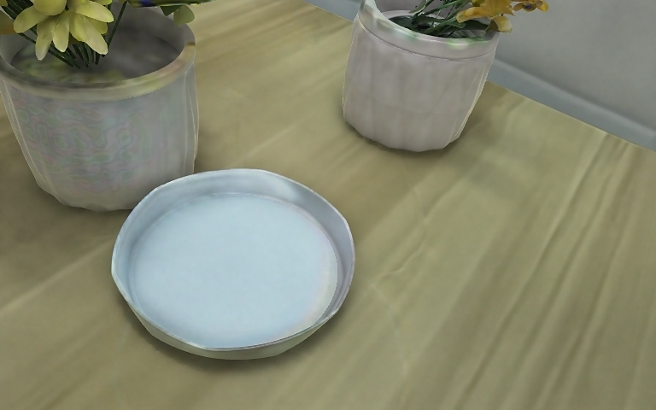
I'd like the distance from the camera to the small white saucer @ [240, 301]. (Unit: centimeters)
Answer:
roughly 23.0 cm
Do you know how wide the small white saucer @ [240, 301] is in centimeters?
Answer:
roughly 11.0 cm
